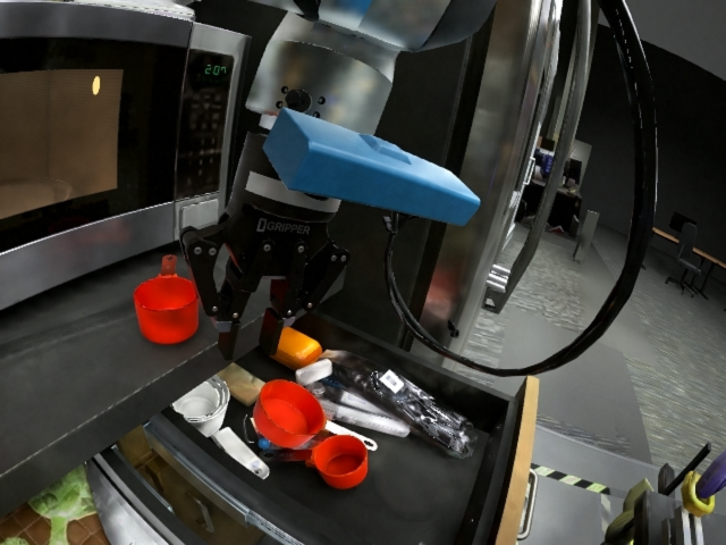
**What's the z-distance of the drawer at (161, 517) from the camera?**
The camera is 7.9 inches from the drawer at (161, 517).

**Determine whether the white utensil at (338, 401) is positioned at a distance of less than 7 inches from the camera. Write 1 for yes and 0 for no.**
0

**Need depth of the spot at pixel (351, 215) from the camera.**
It's 19.7 inches away.

**Depth check: is the appliance door at (470, 253) in front of the spot at pixel (351, 73) from the camera's point of view? Write 1 for yes and 0 for no.**
0

**Q: distance between the clear plastic bag at (456, 438) and the white utensil at (338, 401)?**
It comes to 6.1 inches.

